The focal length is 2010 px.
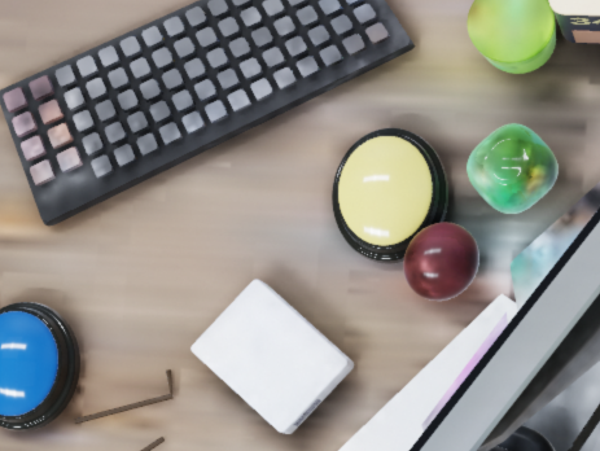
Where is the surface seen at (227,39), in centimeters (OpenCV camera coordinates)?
(-5.4, -13.8, 150.5)

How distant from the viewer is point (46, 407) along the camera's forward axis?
58.34 inches

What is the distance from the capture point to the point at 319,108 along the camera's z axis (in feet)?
4.91

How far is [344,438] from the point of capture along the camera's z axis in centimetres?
145.1

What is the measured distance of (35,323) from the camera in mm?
1483

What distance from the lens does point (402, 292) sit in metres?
1.46

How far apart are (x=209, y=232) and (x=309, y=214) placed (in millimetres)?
77

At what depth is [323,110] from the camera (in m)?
1.50

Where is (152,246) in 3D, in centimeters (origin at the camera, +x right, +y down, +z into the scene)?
(-11.0, 1.6, 150.7)

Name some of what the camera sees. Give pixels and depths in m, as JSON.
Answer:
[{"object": "blue button", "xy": [21, 367], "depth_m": 1.470}, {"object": "keyboard", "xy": [185, 79], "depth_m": 1.507}, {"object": "dark red ball", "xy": [433, 266], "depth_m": 1.409}, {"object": "lime green cylinder", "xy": [499, 34], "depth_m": 1.423}, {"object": "yellow button", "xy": [388, 200], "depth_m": 1.434}]

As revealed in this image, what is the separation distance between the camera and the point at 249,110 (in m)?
1.49

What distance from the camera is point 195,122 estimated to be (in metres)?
1.49

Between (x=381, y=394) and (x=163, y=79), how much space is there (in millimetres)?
285
